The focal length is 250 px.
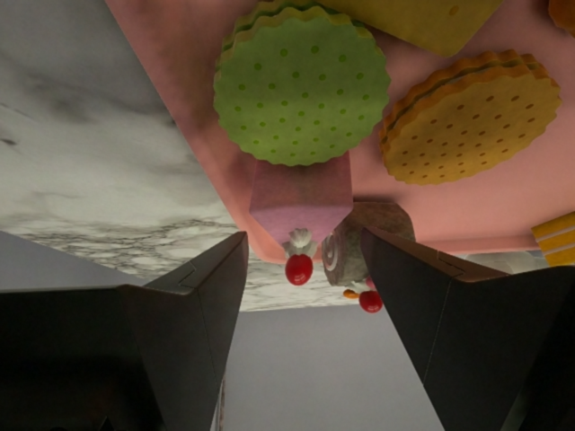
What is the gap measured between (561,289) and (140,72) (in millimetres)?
105

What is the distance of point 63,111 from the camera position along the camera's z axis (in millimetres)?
84

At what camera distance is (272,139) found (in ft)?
0.25

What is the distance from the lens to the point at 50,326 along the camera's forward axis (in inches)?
1.42

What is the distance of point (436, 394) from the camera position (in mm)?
67

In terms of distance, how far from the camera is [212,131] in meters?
0.08

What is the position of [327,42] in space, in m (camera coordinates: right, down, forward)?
(0.008, -0.037, 0.053)

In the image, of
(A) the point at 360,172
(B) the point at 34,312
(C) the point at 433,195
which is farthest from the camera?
(C) the point at 433,195

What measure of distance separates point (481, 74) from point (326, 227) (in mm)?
66

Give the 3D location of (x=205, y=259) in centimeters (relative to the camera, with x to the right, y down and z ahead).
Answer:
(-2.4, 1.3, 7.5)

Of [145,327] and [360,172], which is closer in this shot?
[145,327]

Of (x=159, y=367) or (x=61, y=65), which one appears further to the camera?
(x=61, y=65)

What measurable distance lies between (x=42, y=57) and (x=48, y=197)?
0.288 ft

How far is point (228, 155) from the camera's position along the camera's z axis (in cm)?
9.6

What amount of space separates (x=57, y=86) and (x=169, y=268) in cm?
19.9

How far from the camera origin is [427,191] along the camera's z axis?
0.435 ft

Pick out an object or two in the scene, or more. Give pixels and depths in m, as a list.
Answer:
- round golden-tan baked treat (458,111): 0.074 m
- green round cookie (331,99): 0.066 m

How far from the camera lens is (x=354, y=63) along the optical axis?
0.189 feet
